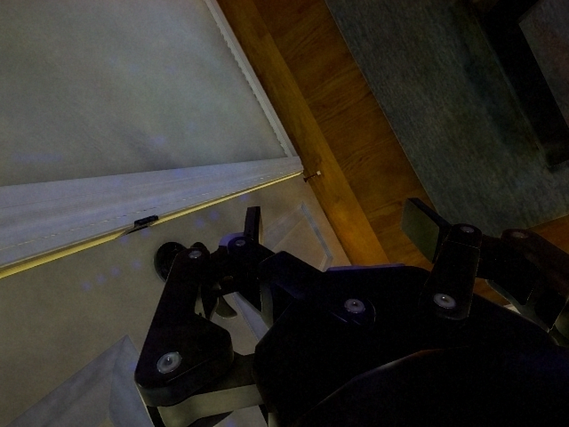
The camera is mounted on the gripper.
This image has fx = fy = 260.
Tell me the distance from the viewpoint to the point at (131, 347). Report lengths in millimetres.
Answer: 280
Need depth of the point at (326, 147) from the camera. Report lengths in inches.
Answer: 46
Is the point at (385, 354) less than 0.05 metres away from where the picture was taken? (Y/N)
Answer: N
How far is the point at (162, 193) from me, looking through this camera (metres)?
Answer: 0.40
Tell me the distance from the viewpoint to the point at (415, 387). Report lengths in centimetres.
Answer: 4
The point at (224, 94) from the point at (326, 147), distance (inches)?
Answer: 20
